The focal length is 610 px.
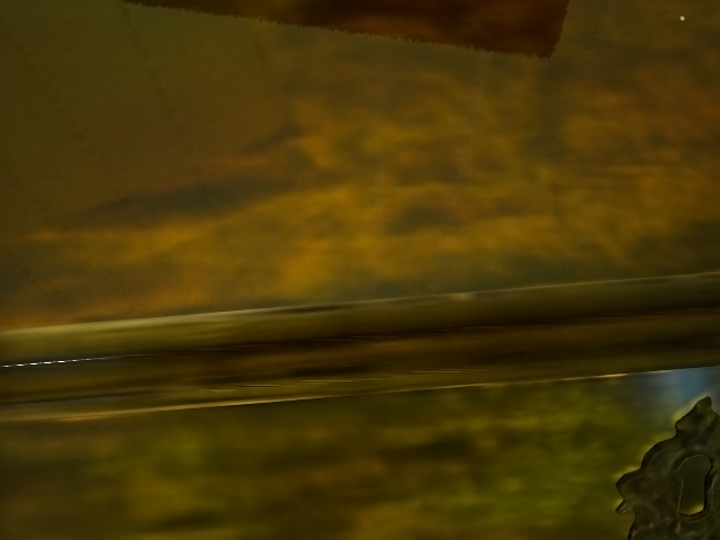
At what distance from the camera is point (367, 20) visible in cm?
19.0

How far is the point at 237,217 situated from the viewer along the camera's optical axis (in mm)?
160

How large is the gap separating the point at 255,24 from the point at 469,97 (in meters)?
0.071

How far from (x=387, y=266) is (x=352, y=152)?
3.6cm

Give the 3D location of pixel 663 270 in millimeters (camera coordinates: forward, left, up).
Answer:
(149, -73, 0)

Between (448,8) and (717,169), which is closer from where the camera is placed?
(717,169)

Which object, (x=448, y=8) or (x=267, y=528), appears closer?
(x=267, y=528)

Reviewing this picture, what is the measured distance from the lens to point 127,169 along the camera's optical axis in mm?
168

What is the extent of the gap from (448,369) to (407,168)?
0.056 metres

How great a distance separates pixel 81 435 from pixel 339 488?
2.42 inches

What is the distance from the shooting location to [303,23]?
7.51 inches

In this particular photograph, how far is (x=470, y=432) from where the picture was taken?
144 millimetres

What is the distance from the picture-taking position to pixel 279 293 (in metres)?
0.150

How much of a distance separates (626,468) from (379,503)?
0.060m

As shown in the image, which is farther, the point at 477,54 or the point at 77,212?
the point at 477,54

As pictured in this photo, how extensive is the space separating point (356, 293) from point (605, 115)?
3.44 inches

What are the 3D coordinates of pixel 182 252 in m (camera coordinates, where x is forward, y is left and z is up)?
(0.156, 0.045, 0.004)

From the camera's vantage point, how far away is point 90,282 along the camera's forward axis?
0.153 metres

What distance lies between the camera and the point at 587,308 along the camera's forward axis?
0.487 ft

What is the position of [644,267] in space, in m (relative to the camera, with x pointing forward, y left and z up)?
(0.149, -0.069, 0.001)

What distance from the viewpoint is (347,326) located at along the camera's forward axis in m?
0.148
